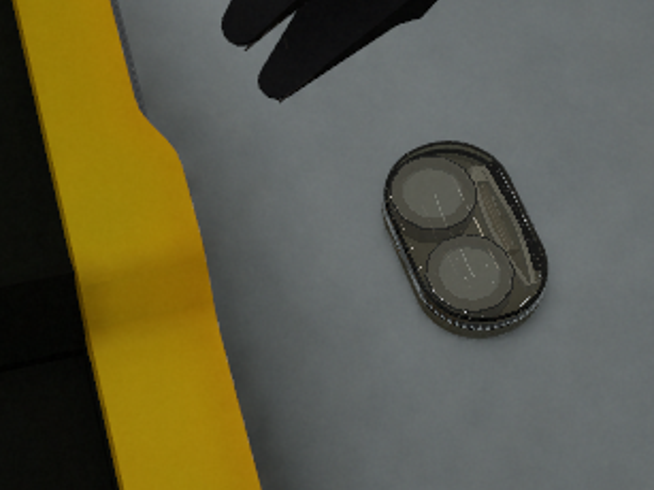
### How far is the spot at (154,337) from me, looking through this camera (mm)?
285 millimeters

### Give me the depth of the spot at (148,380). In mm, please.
282 millimeters

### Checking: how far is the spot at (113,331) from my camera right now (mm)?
284 millimeters

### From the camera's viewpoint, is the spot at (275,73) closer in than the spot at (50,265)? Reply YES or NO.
NO

